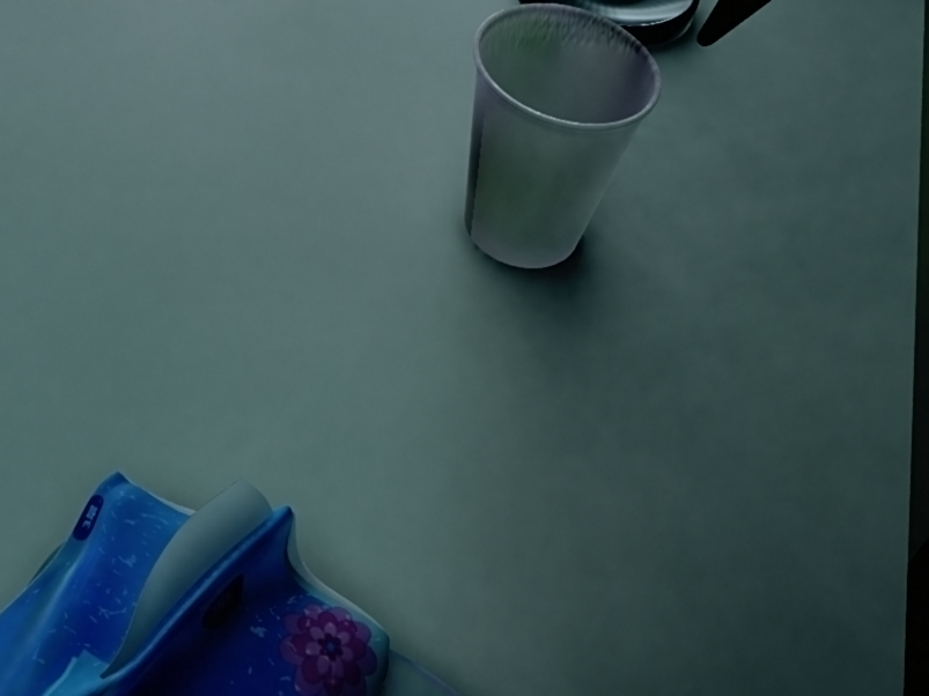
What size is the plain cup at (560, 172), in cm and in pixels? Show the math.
Actual span ≈ 10.3 cm
Edges: (556, 263), (570, 7)
Span in the image = √((570 − 556)² + (263 − 7)²) = 256 px
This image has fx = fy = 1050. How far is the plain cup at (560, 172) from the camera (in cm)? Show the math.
Distance from the camera = focal length × actual span ÷ span in the image = 1050 × 10.3 ÷ 256 = 42.2 cm
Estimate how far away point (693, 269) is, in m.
0.473
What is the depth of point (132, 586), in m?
0.283
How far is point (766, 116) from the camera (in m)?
0.549
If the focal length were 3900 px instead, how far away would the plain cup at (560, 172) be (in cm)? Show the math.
Distance from the camera = focal length × actual span ÷ span in the image = 3900 × 10.3 ÷ 256 = 156.9 cm
